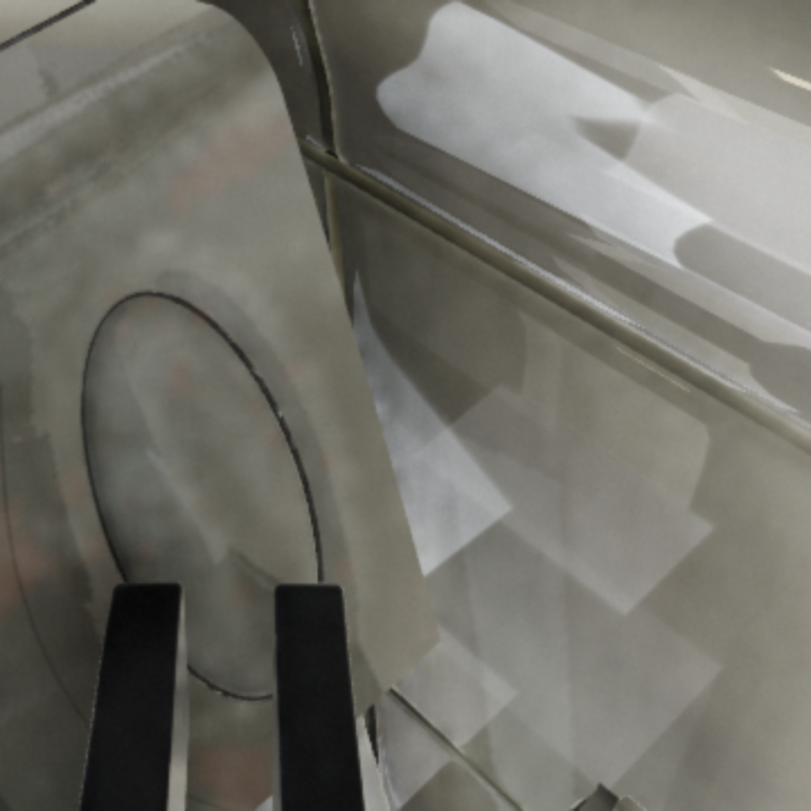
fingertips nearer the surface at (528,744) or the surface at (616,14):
surface at (616,14)
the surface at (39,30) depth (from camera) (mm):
121
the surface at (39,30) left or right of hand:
left
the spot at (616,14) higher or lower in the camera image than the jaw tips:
higher
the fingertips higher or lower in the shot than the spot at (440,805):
higher
